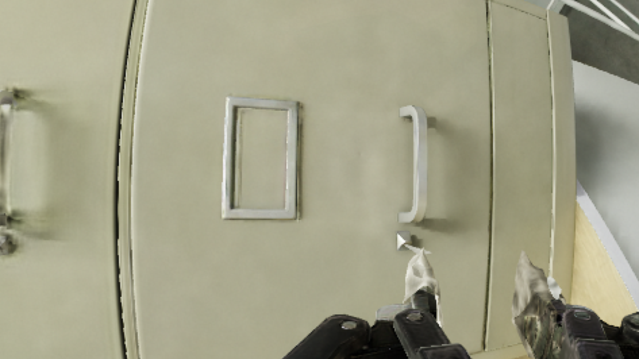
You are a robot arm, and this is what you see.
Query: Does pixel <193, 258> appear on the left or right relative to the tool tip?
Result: Left
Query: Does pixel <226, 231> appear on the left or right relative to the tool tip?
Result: Left
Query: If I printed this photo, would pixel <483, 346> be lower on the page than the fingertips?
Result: Yes
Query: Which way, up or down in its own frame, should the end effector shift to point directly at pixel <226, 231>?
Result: Down
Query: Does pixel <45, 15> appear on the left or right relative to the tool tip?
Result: Left
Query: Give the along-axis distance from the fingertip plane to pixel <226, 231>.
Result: About 119 mm
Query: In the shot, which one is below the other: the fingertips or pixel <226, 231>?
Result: The fingertips
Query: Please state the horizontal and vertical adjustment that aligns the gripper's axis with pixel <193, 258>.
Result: Left 170 mm, down 35 mm
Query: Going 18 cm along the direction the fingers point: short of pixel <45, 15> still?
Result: No
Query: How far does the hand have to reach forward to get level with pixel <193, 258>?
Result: About 104 mm
